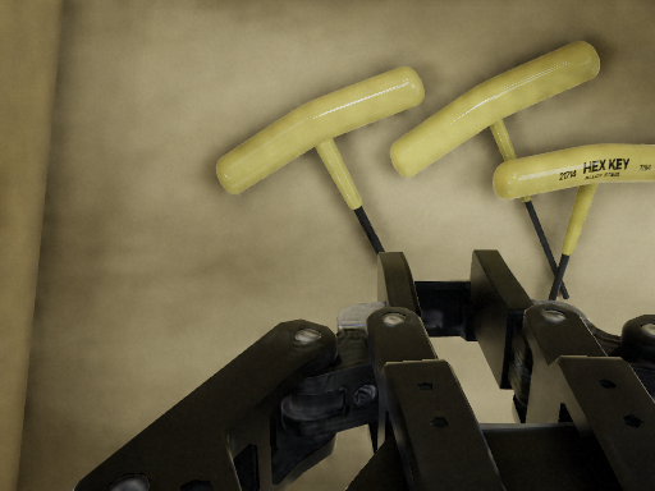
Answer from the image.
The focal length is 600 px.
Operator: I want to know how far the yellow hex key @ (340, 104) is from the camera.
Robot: Roughly 20.4 centimetres.
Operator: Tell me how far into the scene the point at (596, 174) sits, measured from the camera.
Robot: The point at (596, 174) sits about 22.3 centimetres away.
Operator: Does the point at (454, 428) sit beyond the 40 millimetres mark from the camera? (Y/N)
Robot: Y
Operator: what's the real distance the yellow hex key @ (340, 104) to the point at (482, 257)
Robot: 7.7 centimetres
